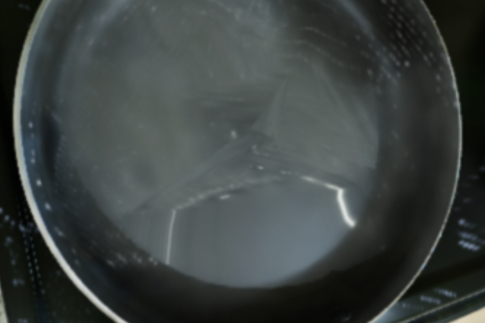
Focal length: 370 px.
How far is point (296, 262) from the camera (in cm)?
25.6
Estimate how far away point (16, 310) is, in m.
0.21
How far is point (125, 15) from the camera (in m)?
0.23
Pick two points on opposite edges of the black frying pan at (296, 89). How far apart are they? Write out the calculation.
Actual size ≈ 26.6 cm
Opposite edges: (13, 109), (439, 237)
Size in the image = √((439 - 13)² + (237 - 109)²) = 445 px
